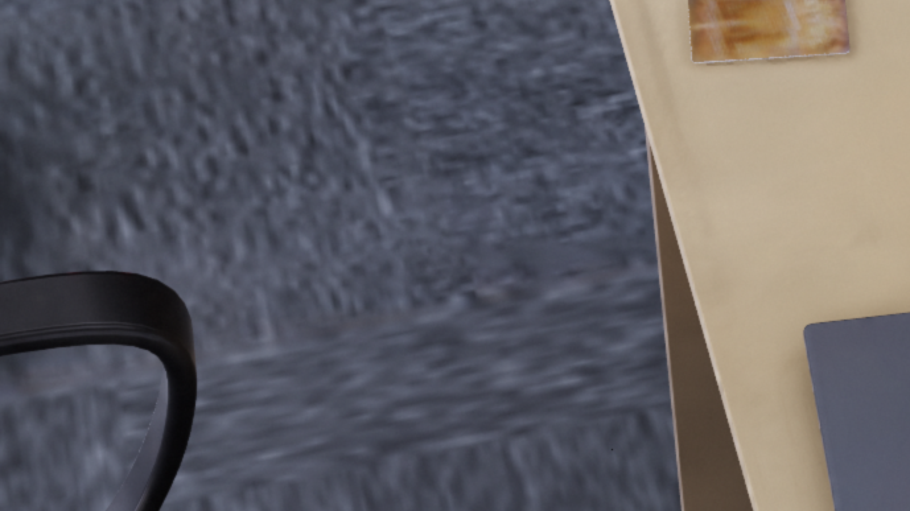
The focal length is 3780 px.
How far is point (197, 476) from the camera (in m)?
2.815
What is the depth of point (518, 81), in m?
3.054
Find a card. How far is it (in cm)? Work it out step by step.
Position in the image: (777, 32)
Edge pixels: (689, 27), (846, 17)
Size in the image = sqrt((846 - 689)^2 + (27 - 17)^2) = 157 px
Actual size ≈ 8.5 cm
Depth = focal length * actual size / size in the image = 3780 * 8.5 / 157 = 204.6 cm
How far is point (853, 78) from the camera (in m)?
2.030
